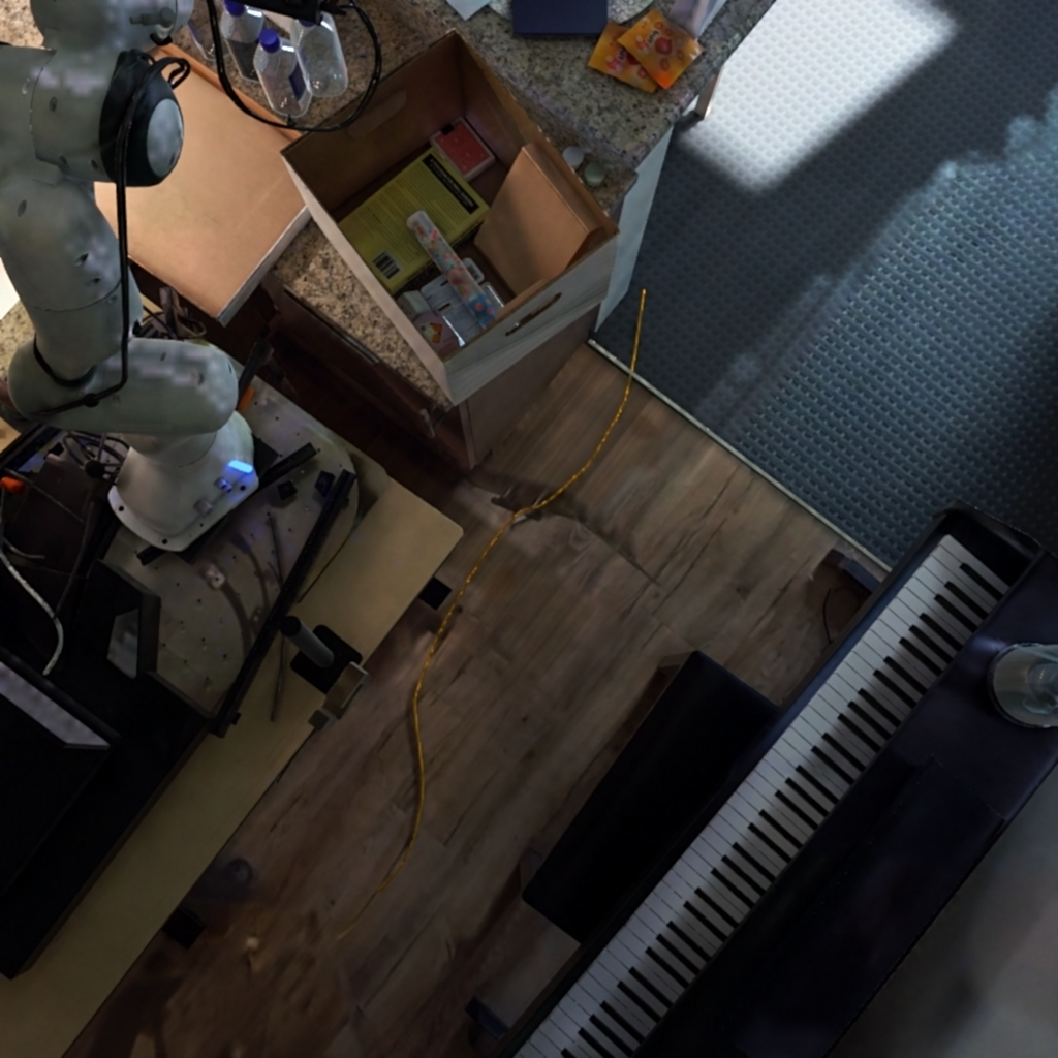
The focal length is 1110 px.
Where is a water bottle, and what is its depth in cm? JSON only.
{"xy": [324, 79], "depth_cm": 167.3}
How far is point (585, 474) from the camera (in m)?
2.627
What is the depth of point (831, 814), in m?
1.741
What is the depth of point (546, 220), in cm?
164.7
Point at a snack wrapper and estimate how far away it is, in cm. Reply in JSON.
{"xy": [601, 60], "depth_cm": 172.6}
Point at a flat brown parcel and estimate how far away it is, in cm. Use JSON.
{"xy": [539, 199], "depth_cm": 163.6}
